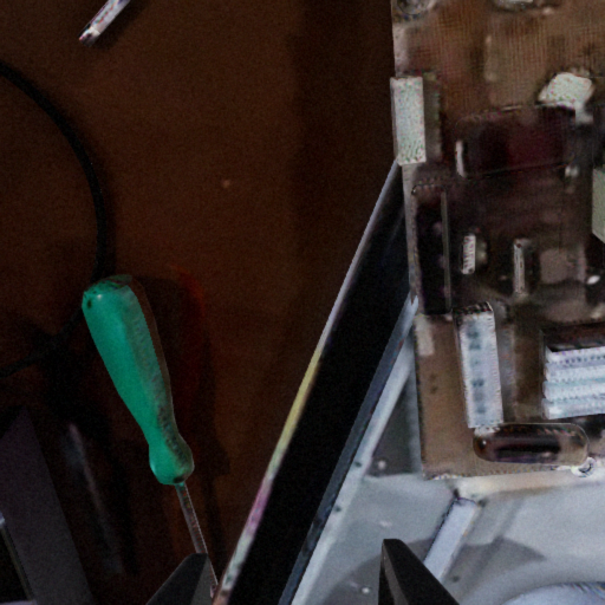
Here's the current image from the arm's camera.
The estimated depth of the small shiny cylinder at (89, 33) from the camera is 20 centimeters.
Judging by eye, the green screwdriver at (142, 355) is 22 centimeters from the camera.
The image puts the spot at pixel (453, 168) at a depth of 19 centimeters.
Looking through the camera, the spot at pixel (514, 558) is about 25 centimeters away.
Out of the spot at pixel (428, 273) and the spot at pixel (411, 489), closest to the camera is the spot at pixel (428, 273).
